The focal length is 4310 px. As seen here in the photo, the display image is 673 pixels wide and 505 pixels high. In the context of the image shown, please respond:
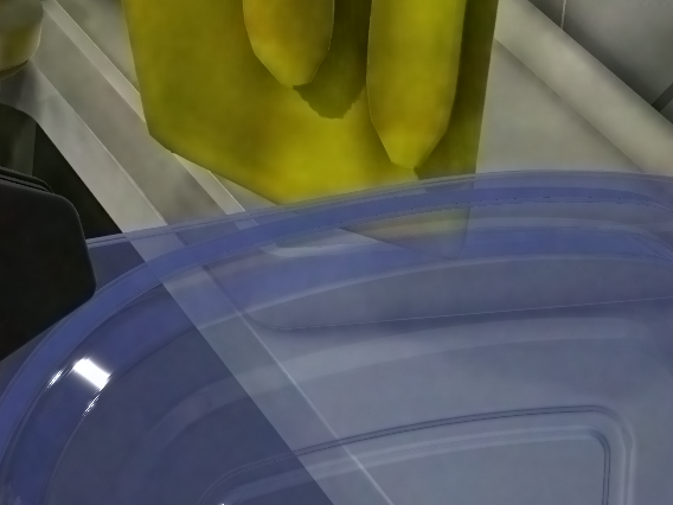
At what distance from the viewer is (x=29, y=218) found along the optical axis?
442 millimetres

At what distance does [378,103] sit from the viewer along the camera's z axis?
90.0 cm

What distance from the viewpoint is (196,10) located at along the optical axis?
91.4 cm

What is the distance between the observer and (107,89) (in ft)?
3.78

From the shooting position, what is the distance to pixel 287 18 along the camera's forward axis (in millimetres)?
891

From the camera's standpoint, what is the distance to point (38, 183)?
1.474 ft
